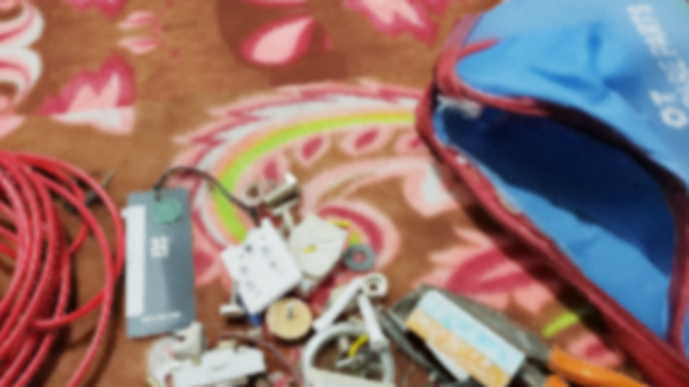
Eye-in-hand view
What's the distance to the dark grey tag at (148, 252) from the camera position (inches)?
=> Around 16.1 inches
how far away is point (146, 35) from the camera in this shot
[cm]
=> Around 52.5 centimetres
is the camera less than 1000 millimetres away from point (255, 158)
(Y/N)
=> Y
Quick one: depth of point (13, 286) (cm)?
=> Around 35.8 centimetres
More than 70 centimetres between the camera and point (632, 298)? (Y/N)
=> N
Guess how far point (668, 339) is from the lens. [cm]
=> Around 37.4 centimetres
